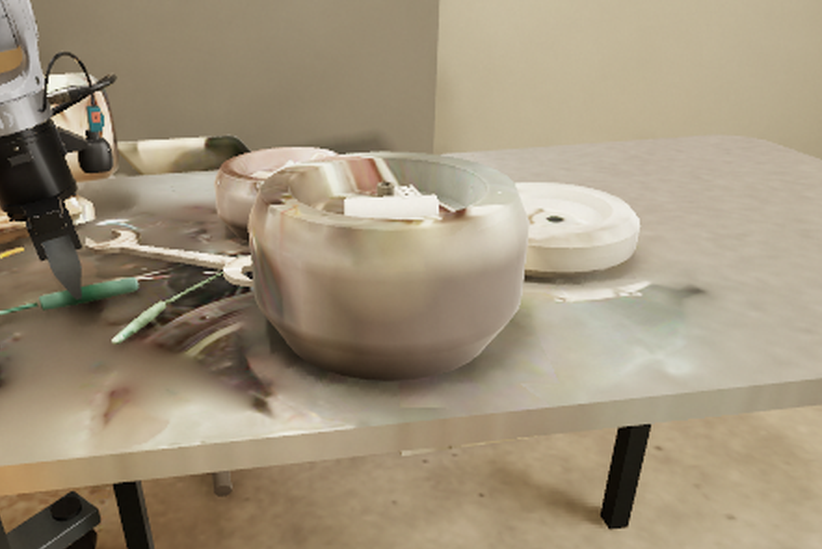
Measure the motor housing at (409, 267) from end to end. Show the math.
Actual size ≈ 20.4 cm
Edge pixels: (251, 267), (524, 267)
Size in the image = 524 − 251 = 273 px
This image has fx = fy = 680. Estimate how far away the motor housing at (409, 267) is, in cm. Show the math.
Depth = focal length × actual size ÷ size in the image = 680 × 20.4 ÷ 273 = 50.8 cm
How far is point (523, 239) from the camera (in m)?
0.502
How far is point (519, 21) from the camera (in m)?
2.156
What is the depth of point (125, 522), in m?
1.230
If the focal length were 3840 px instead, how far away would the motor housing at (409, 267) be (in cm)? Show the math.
Depth = focal length × actual size ÷ size in the image = 3840 × 20.4 ÷ 273 = 286.9 cm
